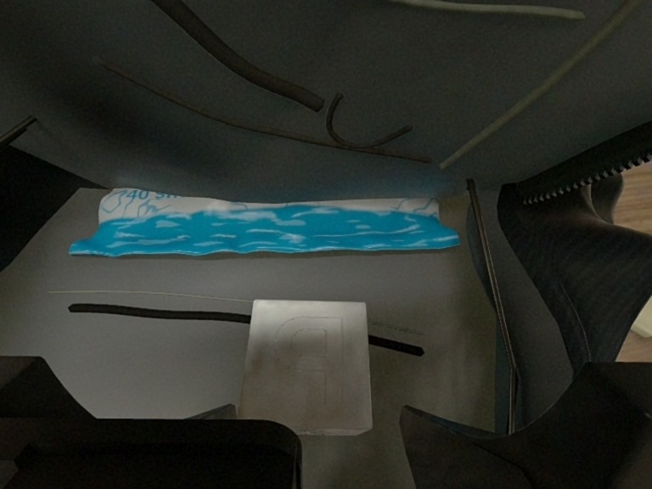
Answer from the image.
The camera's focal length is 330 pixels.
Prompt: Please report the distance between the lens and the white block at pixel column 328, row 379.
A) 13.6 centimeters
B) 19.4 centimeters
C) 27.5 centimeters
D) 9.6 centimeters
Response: A

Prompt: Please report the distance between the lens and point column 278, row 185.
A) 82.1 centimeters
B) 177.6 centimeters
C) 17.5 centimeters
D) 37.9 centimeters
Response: C

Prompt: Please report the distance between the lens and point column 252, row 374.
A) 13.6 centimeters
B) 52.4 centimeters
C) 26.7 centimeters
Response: A

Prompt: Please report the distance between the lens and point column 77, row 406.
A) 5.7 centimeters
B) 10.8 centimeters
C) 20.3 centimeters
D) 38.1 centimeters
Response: A

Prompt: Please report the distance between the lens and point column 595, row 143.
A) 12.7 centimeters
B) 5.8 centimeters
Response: A

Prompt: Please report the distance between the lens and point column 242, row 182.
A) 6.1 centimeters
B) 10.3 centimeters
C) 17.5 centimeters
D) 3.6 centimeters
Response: C

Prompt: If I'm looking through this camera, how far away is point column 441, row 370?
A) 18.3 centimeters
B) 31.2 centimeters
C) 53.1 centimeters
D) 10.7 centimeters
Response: A

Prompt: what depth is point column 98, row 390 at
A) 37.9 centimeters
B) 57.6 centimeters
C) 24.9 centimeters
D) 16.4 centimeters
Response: D

